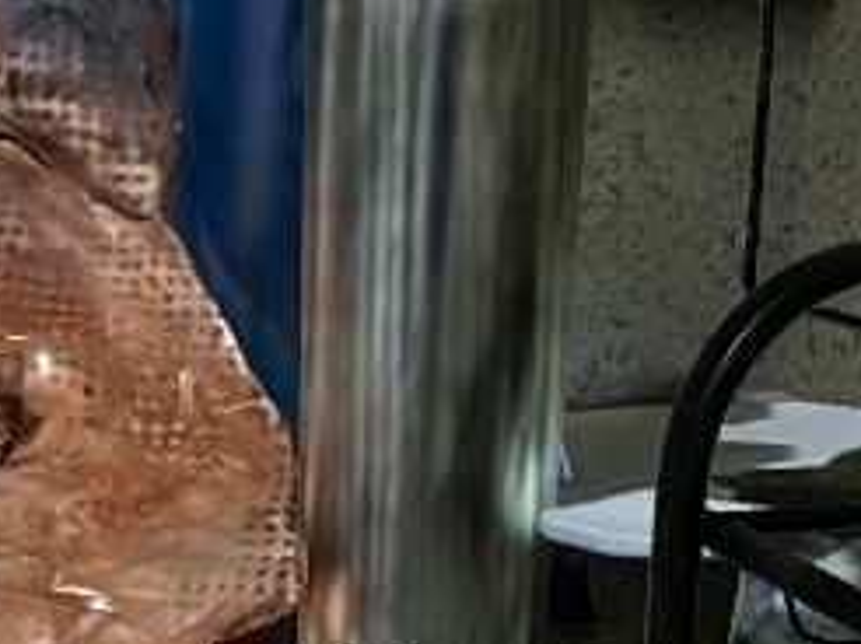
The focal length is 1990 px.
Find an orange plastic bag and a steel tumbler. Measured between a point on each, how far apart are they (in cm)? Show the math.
Orange plastic bag: at (47, 547), depth ≈ 50.7 cm
Steel tumbler: at (456, 477), depth ≈ 51.0 cm
Offset across the image ≈ 10.6 cm
Depth offset = 51.0 − 50.7 = 0.3 cm
Total distance = √(offset across the image² + depth offset²) = √(10.6² + 0.3²) = 10.6 cm
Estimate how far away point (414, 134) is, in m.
0.492
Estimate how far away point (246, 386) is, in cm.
55.9
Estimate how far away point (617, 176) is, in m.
0.873
